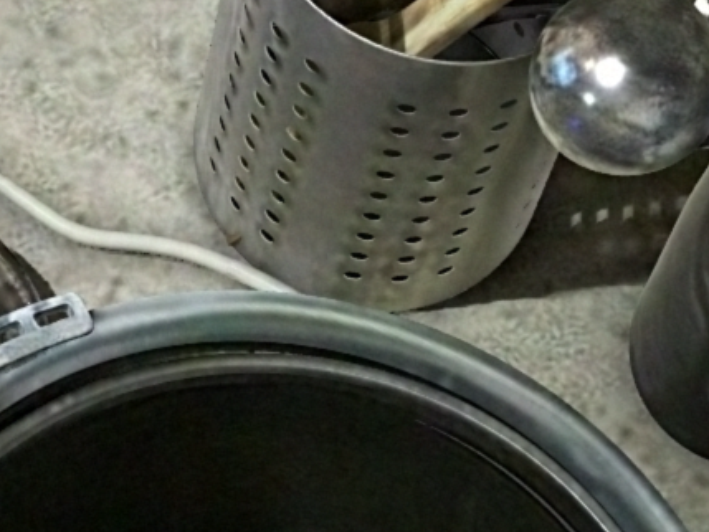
The range from the camera to the cooker at (101, 337) is 1016 millimetres.
In this image, the depth of the spot at (50, 195) is roughly 1268 millimetres.
Measured from the camera, the spot at (488, 144) is 1155 millimetres away.
distance from the steel ladle at (653, 68) to the cooker at (101, 337) is roughly 177 millimetres
The distance from the camera to the steel ladle at (653, 68) is 1071 millimetres.
Weighing the spot at (28, 22) against the spot at (617, 519) for camera distance, the nearer is the spot at (617, 519).
